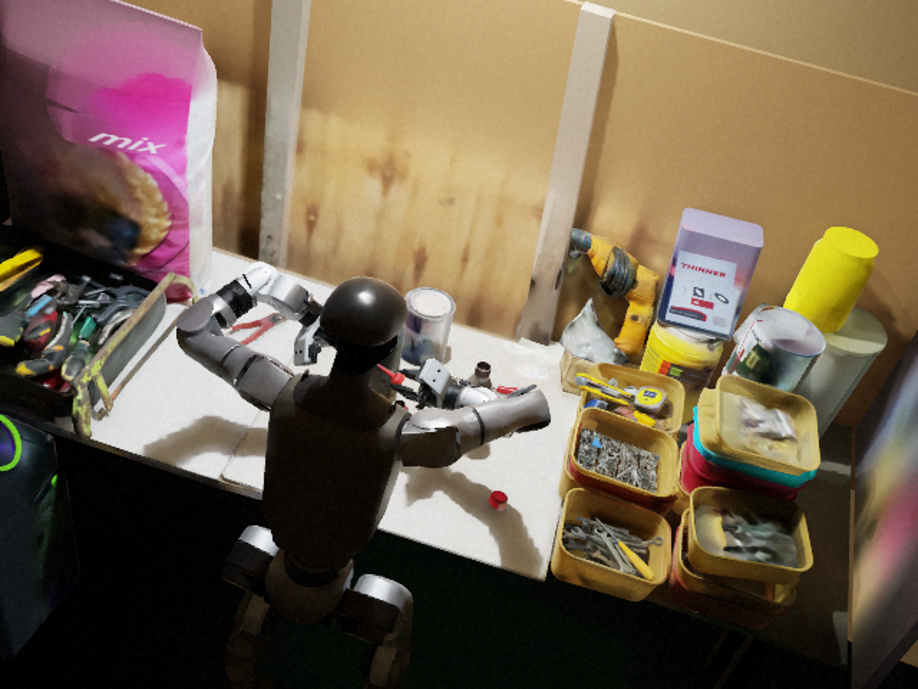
Teleop here, how wide is the thinner can located at (699, 264) so I can set the jaws (m)?
about 0.16 m
Tell me the actual length of the thinner can located at (699, 264). (in m)
about 0.25 m
For this image, determine the depth of the thinner can located at (699, 264). (in m)
about 1.95 m
